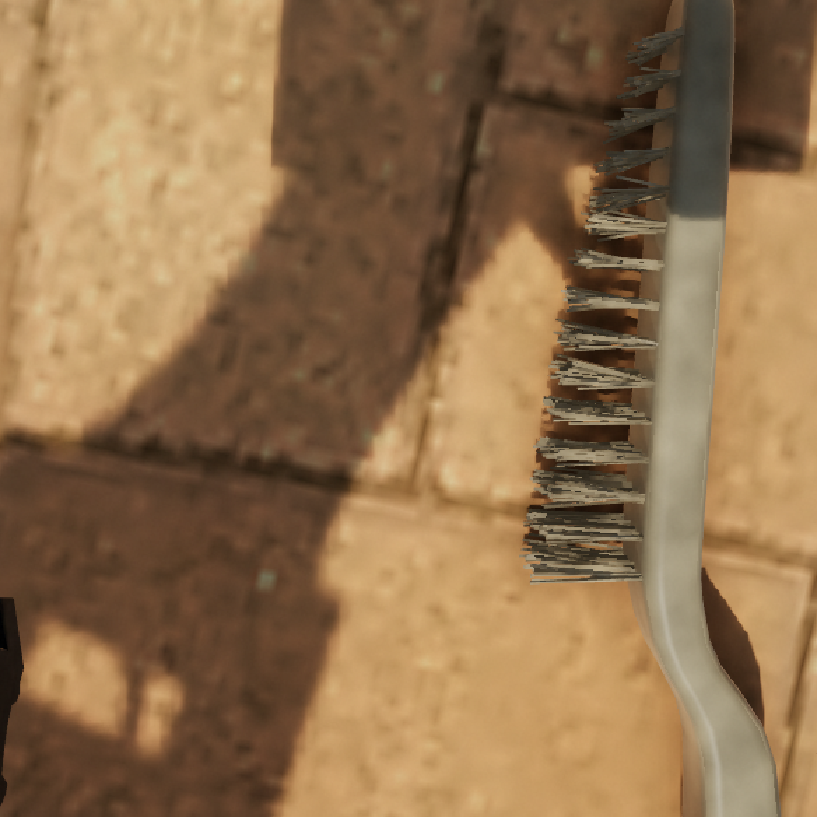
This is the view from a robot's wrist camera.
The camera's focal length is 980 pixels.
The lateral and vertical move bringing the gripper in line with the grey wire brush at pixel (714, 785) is 5.9 cm right and 12.6 cm down.
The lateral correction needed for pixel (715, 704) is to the right.
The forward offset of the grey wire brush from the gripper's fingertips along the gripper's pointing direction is 8.8 cm.
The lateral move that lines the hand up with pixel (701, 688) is 5.6 cm right.
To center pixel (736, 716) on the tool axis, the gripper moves 6.4 cm right and 11.2 cm down.
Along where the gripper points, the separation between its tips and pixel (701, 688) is 9.6 cm.
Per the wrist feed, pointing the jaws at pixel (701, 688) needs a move down.
